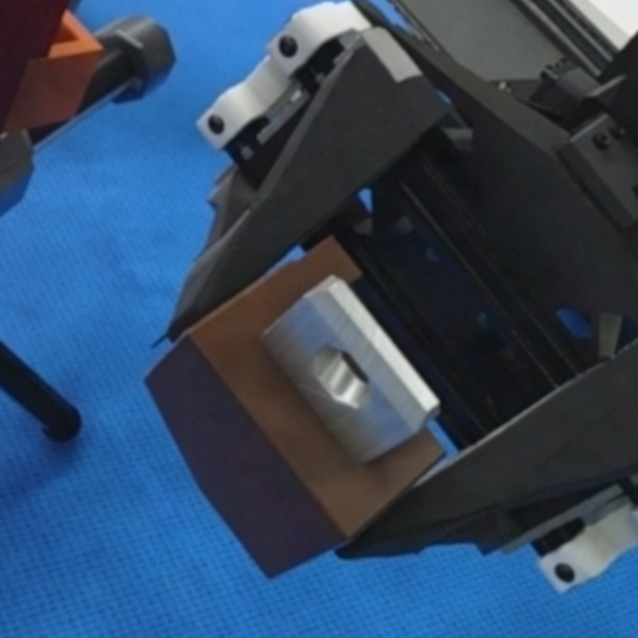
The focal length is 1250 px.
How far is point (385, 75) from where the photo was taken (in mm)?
288

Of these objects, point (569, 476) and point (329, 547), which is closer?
point (329, 547)

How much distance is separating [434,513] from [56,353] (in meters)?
0.222

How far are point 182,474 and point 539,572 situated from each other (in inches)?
5.60

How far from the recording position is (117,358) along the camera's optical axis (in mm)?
450

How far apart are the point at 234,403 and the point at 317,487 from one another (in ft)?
0.069

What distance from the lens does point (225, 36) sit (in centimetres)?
63.4

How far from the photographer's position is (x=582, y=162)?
0.307 meters

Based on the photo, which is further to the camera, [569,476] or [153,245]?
[153,245]

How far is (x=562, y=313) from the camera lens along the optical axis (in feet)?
1.955

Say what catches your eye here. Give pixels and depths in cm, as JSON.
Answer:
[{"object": "brown grip", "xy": [355, 416], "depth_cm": 22.4}]

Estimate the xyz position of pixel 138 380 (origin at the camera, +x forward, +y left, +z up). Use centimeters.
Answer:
(44.7, 6.5, -2.2)

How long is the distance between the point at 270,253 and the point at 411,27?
0.470 m

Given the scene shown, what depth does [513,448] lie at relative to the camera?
26.3cm

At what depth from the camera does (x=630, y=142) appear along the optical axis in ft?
1.072

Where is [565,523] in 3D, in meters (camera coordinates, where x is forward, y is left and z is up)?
(0.308, -0.058, -0.049)

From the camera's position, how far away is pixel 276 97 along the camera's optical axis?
1.026 ft
